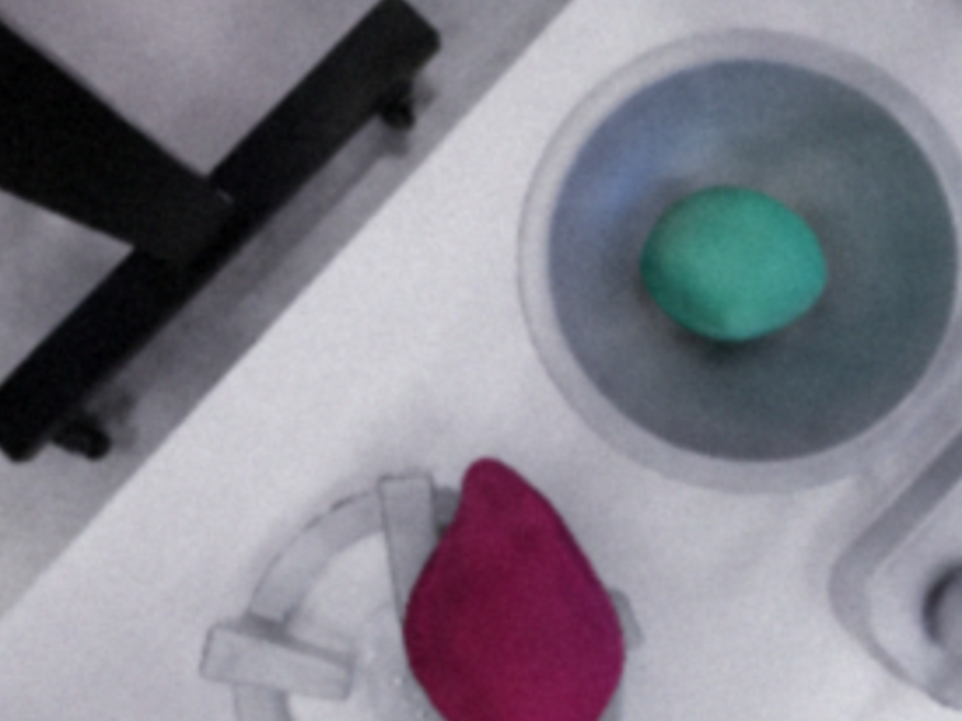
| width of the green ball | 0.066 m |
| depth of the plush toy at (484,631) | 0.139 m |
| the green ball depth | 0.207 m |
